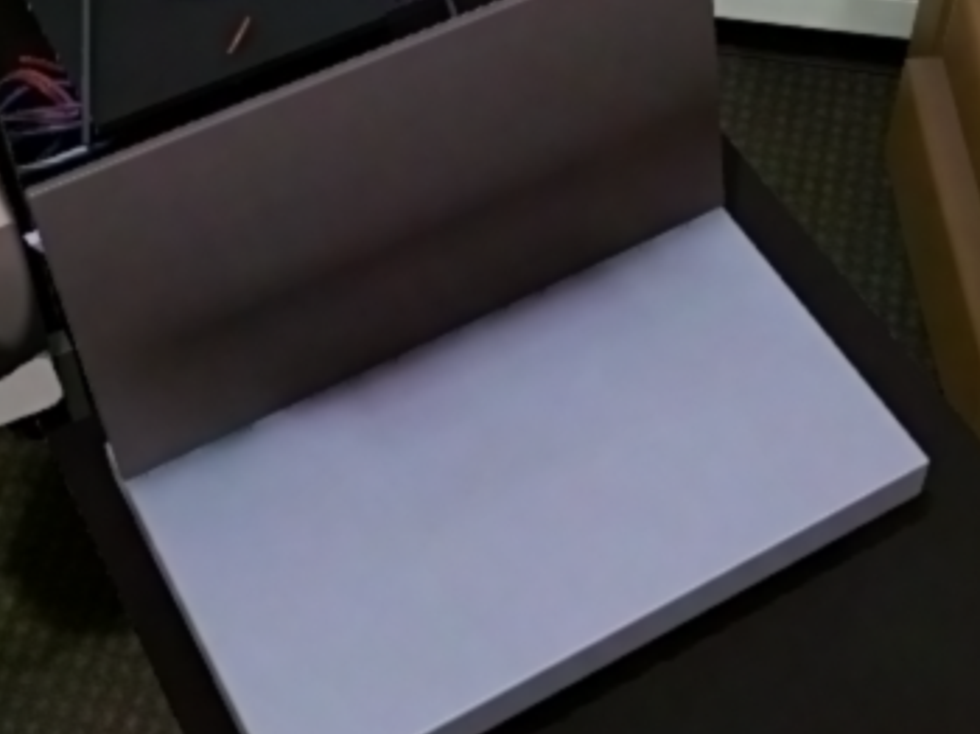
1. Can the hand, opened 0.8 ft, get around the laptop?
No.
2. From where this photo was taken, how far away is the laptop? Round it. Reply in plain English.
Along the camera's viewing axis, the laptop is 4 ft out.
